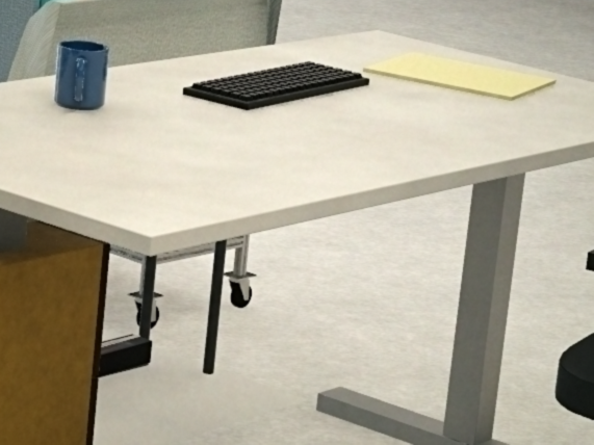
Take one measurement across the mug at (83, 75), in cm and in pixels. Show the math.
True span ≈ 7.9 cm
Opposite edges: (56, 73), (107, 77)
Span in pixels = √((107 − 56)² + (77 − 73)²) = 51 px
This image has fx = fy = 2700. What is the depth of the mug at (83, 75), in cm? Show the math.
Depth = focal length × true span ÷ span in pixels = 2700 × 7.9 ÷ 51 = 418.2 cm
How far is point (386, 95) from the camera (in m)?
4.535
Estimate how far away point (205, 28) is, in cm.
501.2
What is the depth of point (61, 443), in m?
3.941
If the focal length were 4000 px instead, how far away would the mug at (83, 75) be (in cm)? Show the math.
Depth = focal length × true span ÷ span in pixels = 4000 × 7.9 ÷ 51 = 619.6 cm
